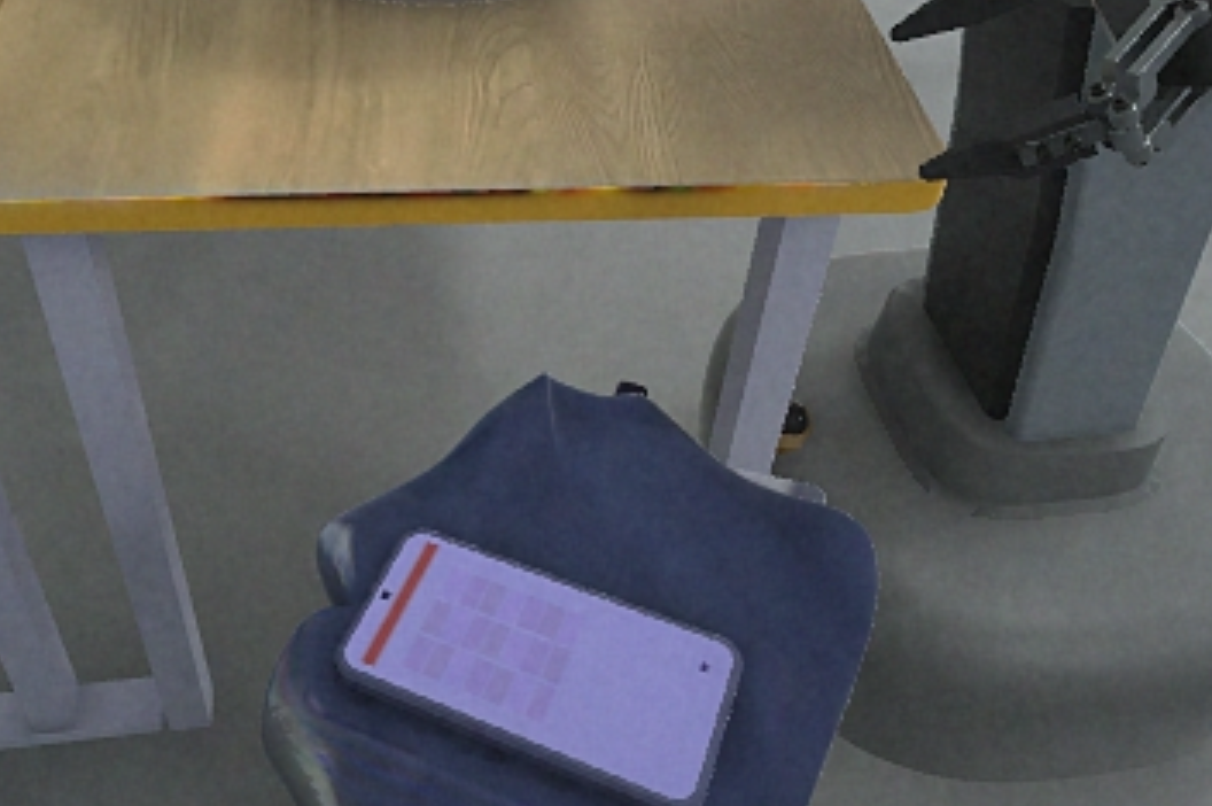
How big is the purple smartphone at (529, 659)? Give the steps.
True span ≈ 16.0 cm
Edges: (368, 592), (722, 740)
Span in the image = sqrt((722 - 368)^2 + (740 - 592)^2) = 384 px
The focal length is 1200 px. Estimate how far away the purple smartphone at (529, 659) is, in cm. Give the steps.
Distance = focal length * true span / span in the image = 1200 * 16.0 / 384 = 50.0 cm
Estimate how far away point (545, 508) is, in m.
0.575
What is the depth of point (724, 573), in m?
0.555
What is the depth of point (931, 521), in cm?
108.0
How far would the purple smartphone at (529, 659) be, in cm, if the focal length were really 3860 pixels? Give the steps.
Distance = focal length * true span / span in the image = 3860 * 16.0 / 384 = 160.8 cm
